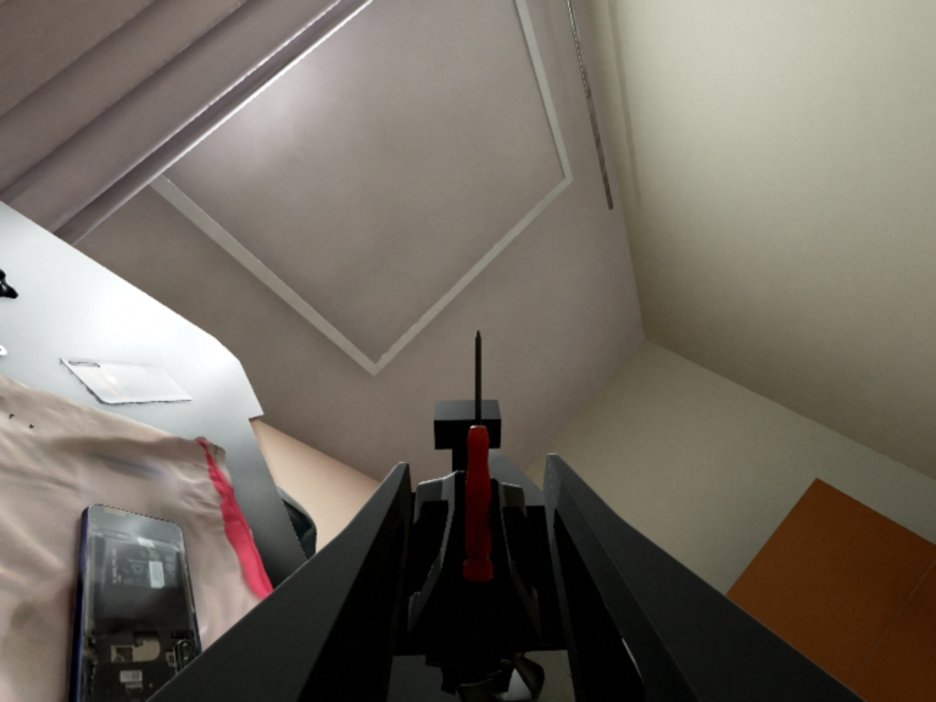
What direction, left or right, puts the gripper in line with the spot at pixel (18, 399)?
Confirmed: left.
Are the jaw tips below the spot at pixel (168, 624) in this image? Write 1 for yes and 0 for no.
0.
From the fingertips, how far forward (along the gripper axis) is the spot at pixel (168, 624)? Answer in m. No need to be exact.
0.06 m forward.
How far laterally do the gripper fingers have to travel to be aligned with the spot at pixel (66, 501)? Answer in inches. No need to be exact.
That's 12 in left.
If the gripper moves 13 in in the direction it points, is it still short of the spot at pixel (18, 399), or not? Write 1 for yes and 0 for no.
0
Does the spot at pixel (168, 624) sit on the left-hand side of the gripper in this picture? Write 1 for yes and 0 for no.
1
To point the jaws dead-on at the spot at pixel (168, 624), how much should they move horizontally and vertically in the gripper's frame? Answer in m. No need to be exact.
Move 0.20 m left and 0.20 m down.
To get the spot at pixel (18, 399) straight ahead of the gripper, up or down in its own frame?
The gripper should go down.
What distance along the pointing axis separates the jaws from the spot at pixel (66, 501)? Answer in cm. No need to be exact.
About 12 cm, forward only.
